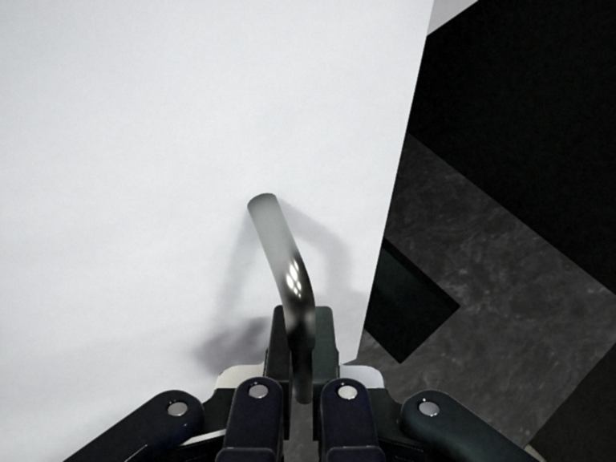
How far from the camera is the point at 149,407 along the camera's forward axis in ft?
0.426

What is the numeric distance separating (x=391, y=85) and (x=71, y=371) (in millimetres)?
135

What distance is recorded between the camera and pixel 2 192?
0.103 metres

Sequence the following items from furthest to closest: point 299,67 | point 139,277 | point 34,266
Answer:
1. point 139,277
2. point 34,266
3. point 299,67

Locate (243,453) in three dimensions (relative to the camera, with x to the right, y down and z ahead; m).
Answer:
(-0.013, 0.045, 0.113)

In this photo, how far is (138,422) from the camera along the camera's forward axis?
0.125m

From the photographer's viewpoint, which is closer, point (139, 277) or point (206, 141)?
point (206, 141)

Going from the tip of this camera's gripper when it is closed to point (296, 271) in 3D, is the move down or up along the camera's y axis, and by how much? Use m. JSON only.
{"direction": "up", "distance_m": 0.024}

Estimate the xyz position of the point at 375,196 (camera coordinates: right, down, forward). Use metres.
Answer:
(0.019, -0.010, 0.156)

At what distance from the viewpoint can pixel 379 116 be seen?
126 millimetres

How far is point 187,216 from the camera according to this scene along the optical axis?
0.130 meters

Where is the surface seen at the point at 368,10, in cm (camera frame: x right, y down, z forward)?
(1.1, -3.9, 9.9)

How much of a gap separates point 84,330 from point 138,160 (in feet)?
0.235

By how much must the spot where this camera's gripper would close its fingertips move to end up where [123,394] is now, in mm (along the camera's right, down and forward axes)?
(-69, 30, 31)

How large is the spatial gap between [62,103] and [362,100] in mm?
59

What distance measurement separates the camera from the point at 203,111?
0.104 metres

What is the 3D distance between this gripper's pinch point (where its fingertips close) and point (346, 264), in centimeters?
2.7

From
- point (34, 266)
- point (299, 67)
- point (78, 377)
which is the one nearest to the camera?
point (299, 67)

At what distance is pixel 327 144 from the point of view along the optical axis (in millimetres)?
127

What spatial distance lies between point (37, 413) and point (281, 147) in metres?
0.144

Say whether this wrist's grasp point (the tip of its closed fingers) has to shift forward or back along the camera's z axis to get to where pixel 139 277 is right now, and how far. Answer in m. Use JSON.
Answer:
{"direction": "back", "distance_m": 0.035}

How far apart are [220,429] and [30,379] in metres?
0.078

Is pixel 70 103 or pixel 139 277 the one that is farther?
pixel 139 277

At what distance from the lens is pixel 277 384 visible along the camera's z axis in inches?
5.40

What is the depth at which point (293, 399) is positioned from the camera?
741 mm

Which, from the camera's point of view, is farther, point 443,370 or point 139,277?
point 443,370

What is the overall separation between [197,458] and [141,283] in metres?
0.047
